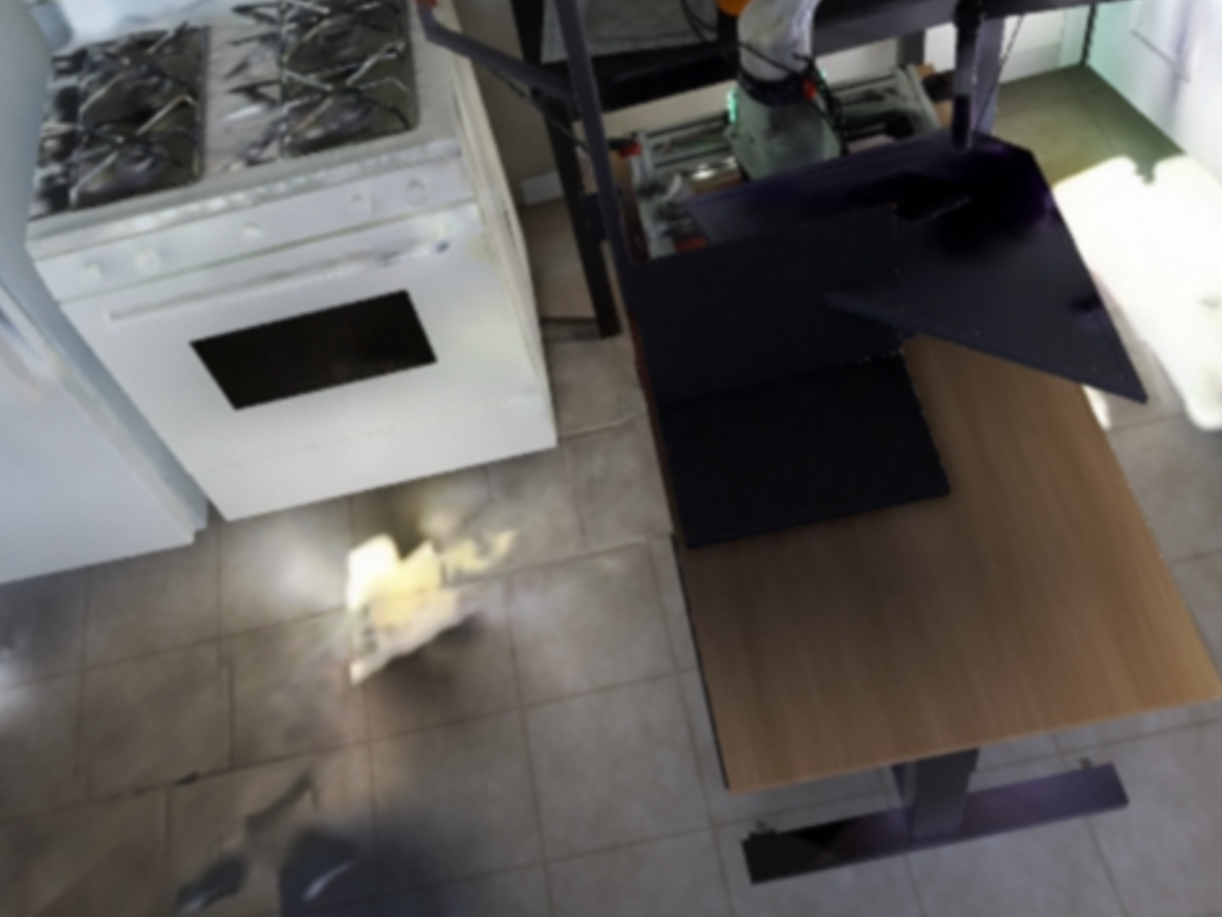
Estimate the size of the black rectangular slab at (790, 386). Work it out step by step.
Physical size ≈ 40.7 cm
Edges: (758, 233), (819, 523)
Size in pixels = √((819 − 758)² + (523 − 233)²) = 296 px
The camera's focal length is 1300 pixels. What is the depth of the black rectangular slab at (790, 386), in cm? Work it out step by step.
Depth = focal length × physical size ÷ size in pixels = 1300 × 40.7 ÷ 296 = 178.8 cm
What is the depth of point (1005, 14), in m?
1.75
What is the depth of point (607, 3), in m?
2.48
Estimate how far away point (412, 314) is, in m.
2.40
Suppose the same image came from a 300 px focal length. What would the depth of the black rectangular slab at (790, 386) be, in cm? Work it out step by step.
Depth = focal length × physical size ÷ size in pixels = 300 × 40.7 ÷ 296 = 41.2 cm
